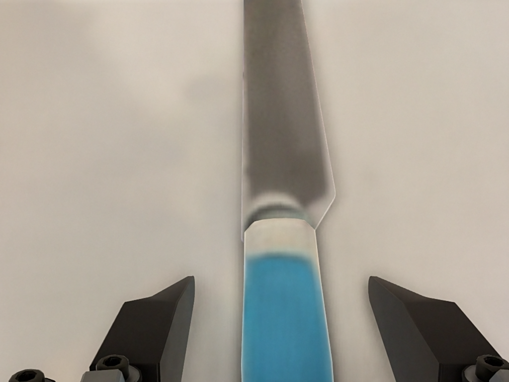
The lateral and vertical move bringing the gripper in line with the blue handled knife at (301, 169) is one centimetre right and three centimetres up.
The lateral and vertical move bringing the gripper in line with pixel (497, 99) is nine centimetres right and five centimetres up.
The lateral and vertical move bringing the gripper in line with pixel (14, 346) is eight centimetres left and two centimetres down.
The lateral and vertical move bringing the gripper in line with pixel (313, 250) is one centimetre right and one centimetre up.
